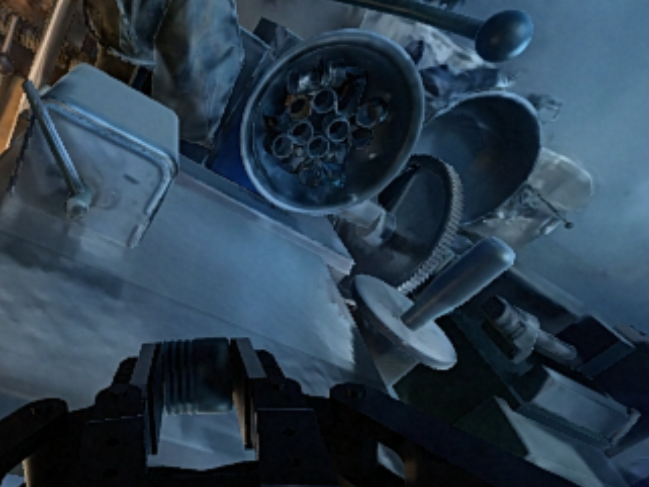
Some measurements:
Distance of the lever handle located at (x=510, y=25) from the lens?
The camera is 17 in from the lever handle located at (x=510, y=25).
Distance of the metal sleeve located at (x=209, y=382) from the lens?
The camera is 6 in from the metal sleeve located at (x=209, y=382).
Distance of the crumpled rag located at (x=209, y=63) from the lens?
The camera is 16 in from the crumpled rag located at (x=209, y=63).
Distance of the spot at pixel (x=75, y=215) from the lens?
The camera is 9 in from the spot at pixel (x=75, y=215).
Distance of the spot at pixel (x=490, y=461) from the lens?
The camera is 3 in from the spot at pixel (x=490, y=461).
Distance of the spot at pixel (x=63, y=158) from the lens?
The camera is 9 in from the spot at pixel (x=63, y=158).
